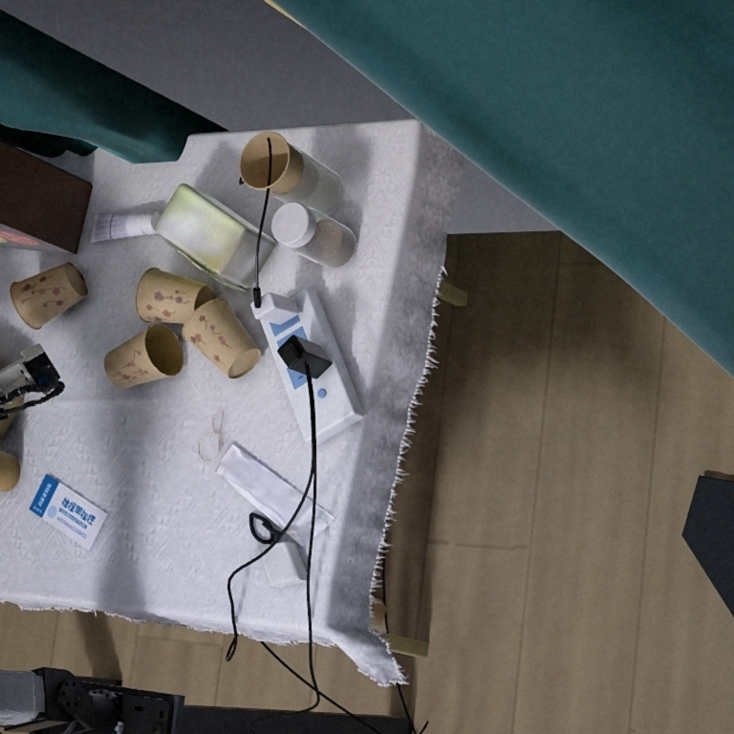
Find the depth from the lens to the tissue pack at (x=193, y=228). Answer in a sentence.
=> It's roughly 2.0 m from the lens.
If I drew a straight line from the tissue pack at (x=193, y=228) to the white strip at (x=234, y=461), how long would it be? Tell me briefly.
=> About 0.3 m apart.
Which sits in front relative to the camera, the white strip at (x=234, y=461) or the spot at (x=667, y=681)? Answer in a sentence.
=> The white strip at (x=234, y=461) is closer.
